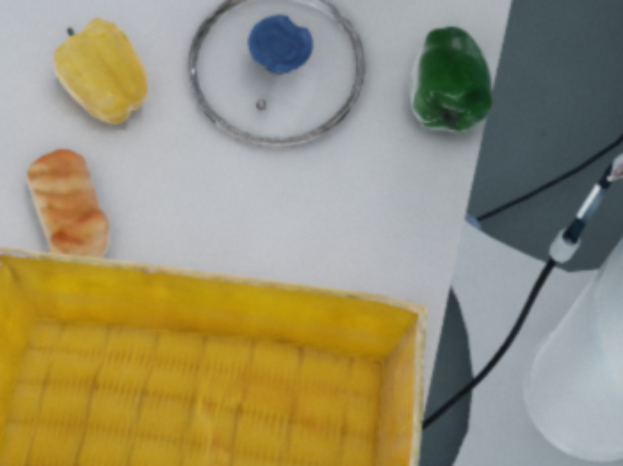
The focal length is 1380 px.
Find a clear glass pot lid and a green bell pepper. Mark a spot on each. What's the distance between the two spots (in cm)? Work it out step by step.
Clear glass pot lid: pixel (303, 79), depth ~ 131.6 cm
Green bell pepper: pixel (456, 59), depth ~ 126.6 cm
Difference in the image plane ~ 13.6 cm
Depth difference = 131.6 - 126.6 = 5.0 cm
Distance = sqrt(difference in the image plane**2 + depth difference**2) = sqrt(13.6**2 + 5.0**2) = 14.5 cm
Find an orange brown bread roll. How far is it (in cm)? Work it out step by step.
Position in the image: (68, 201)
Opposite edges: (39, 217), (97, 197)
Apparent size = sqrt((97 - 39)**2 + (217 - 197)**2) = 61 px
Real size ~ 5.7 cm
Distance from the camera = focal length * real size / apparent size = 1380 * 5.7 / 61 = 129.0 cm
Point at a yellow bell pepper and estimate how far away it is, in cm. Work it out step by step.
Position in the image: (86, 59)
Opposite edges: (69, 35), (140, 106)
Apparent size = sqrt((140 - 69)**2 + (106 - 35)**2) = 100 px
Real size ~ 9.4 cm
Distance from the camera = focal length * real size / apparent size = 1380 * 9.4 / 100 = 129.7 cm
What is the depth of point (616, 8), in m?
2.20
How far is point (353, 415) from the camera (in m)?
1.22
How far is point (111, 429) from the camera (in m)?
1.22
